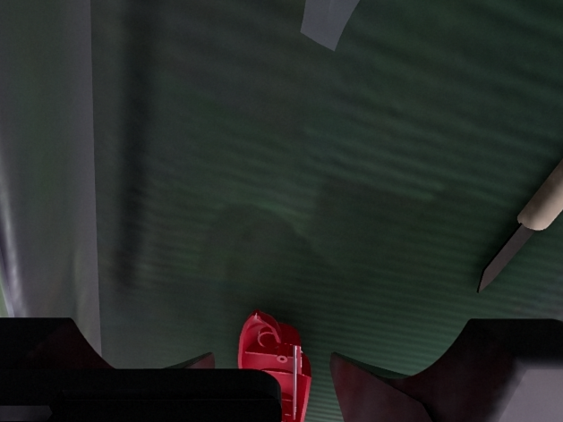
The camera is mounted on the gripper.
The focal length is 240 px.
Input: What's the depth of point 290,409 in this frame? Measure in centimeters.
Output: 16 centimeters
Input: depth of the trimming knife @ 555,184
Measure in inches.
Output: 4 inches
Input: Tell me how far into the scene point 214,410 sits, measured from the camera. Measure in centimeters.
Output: 3 centimeters
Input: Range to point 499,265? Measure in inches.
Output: 5 inches
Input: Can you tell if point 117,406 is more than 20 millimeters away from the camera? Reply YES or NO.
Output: YES
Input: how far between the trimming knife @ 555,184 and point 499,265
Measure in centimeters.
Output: 4 centimeters
